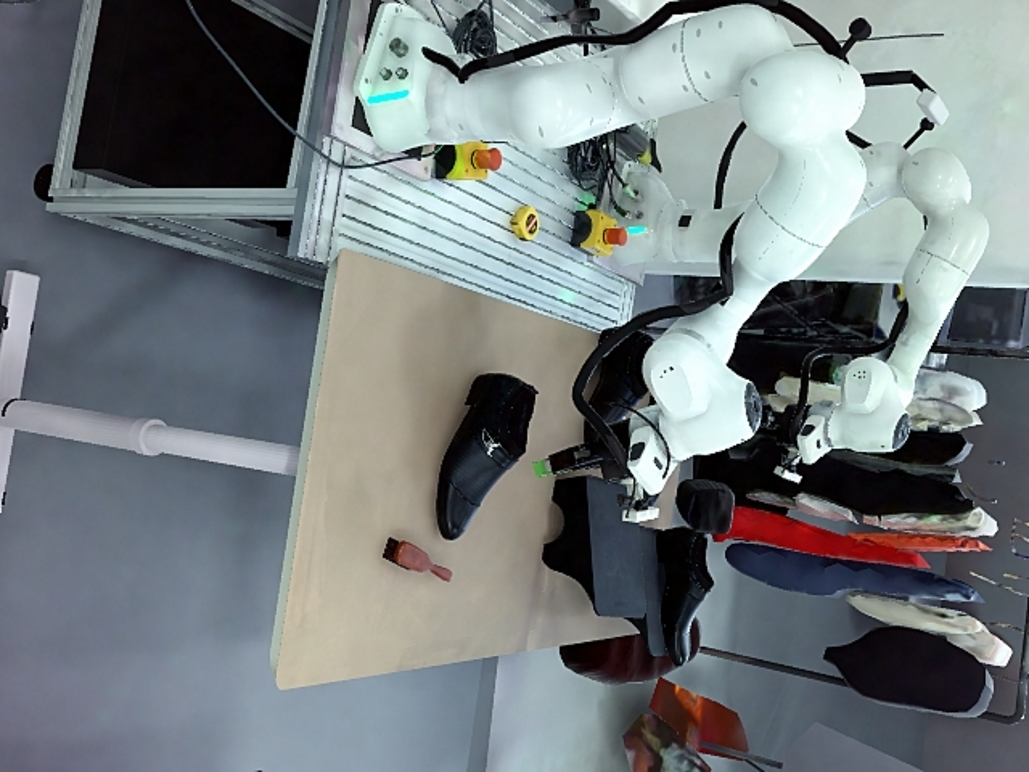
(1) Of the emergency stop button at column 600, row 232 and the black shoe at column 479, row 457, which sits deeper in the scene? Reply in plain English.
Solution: The emergency stop button, it's more distant.
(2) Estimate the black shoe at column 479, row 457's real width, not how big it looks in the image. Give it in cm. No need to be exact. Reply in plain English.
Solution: I'd put it at 10 cm.
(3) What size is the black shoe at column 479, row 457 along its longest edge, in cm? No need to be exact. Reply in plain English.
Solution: About 27 cm.
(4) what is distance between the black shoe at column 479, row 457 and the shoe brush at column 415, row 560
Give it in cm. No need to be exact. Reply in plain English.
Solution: Roughly 19 cm in a straight line.
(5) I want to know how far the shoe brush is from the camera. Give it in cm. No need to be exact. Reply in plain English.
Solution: Around 165 cm.
